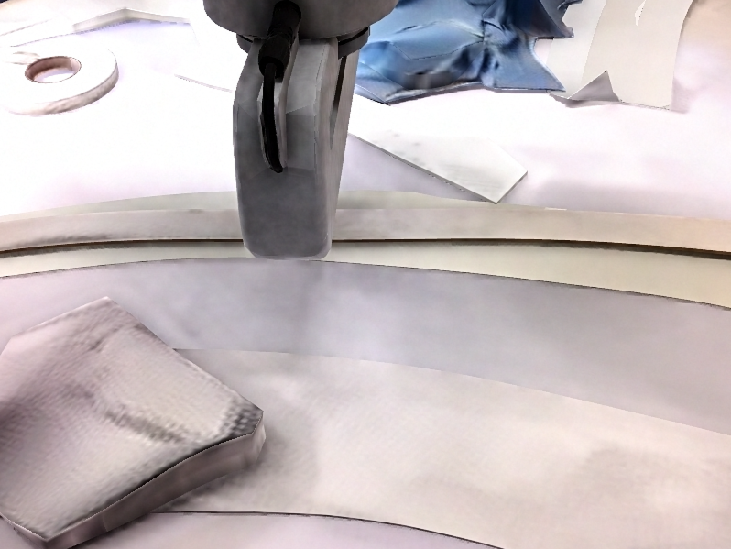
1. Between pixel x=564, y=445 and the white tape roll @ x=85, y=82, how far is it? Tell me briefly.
Just about 428 mm.
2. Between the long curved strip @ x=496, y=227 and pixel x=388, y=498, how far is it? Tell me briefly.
Just about 178 mm.
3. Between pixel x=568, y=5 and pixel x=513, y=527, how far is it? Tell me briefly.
Just about 481 mm.
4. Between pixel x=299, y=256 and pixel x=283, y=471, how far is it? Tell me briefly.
Just about 90 mm.
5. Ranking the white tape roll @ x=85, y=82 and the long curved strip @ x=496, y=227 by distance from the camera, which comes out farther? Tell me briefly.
The white tape roll is more distant.
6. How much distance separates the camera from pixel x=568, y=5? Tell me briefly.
It's roughly 664 mm from the lens.
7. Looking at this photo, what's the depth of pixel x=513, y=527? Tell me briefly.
Maybe 316 mm.
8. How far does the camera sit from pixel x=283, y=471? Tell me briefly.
Depth: 339 mm.
